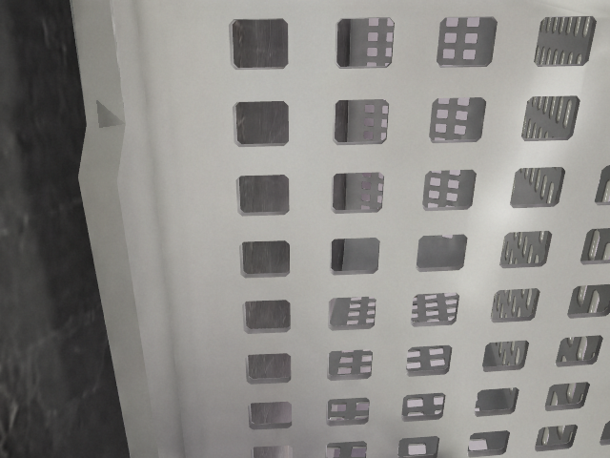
### Camera distance of the surface at <264, 123>? [cm]
19.7 cm

### How far away does the surface at <30, 62> sit from the point where this was shot? [cm]
8.0 cm

### What's the camera's distance to the surface at <239, 149>? [cm]
6.9 cm

